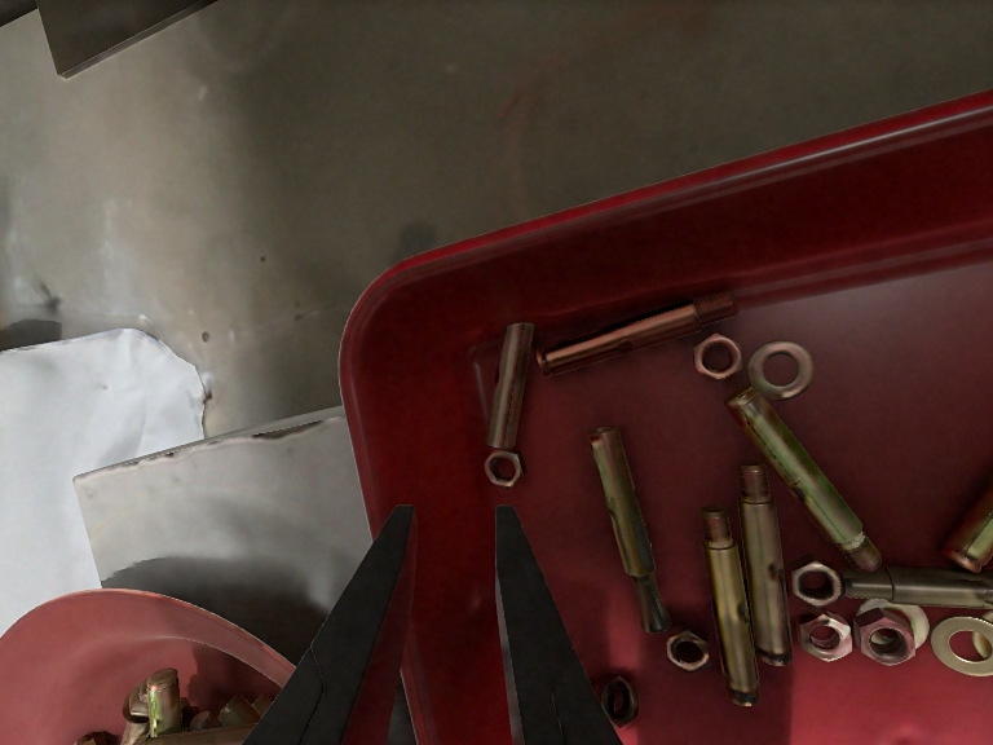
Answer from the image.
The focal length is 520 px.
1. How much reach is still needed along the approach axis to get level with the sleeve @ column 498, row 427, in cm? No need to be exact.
It's 4 centimetres.
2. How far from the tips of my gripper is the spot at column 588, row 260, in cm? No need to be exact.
Roughly 7 centimetres.
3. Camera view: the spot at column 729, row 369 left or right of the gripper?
Should be right.
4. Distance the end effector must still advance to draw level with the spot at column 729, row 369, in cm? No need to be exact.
The spot at column 729, row 369 is 4 centimetres ahead.
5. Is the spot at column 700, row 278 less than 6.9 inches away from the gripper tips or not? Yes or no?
yes
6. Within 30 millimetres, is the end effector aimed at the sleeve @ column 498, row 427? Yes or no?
yes
